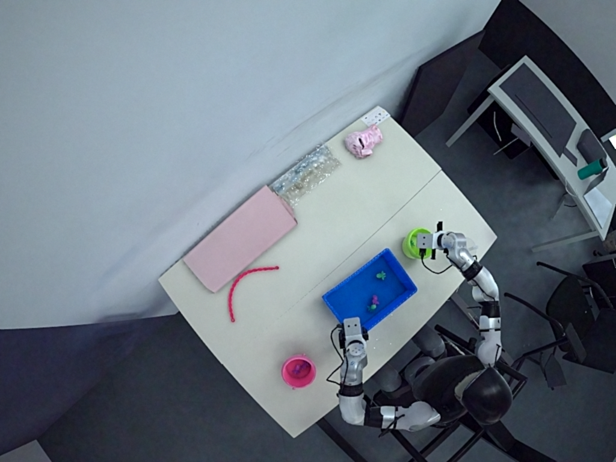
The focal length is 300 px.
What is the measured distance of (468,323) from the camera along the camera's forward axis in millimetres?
1798

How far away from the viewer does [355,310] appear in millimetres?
1052

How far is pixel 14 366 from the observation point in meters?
0.583

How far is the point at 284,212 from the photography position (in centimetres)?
107.2

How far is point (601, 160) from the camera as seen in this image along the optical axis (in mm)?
1095

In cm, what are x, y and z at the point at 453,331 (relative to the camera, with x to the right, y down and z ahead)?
(100.4, 69.3, 178.3)

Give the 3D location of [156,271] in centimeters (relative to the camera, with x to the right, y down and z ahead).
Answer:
(-57.0, 15.1, 100.8)

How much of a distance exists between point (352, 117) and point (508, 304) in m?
1.812

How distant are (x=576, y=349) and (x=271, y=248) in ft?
5.768

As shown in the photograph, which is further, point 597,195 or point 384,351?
point 597,195

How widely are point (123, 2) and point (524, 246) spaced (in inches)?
103.83

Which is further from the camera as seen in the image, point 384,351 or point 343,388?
point 384,351

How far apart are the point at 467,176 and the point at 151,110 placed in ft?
7.237

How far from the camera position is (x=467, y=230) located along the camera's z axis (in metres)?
1.142

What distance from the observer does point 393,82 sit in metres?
1.169

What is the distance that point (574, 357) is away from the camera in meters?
1.120

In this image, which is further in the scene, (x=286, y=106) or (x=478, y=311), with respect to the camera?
(x=478, y=311)

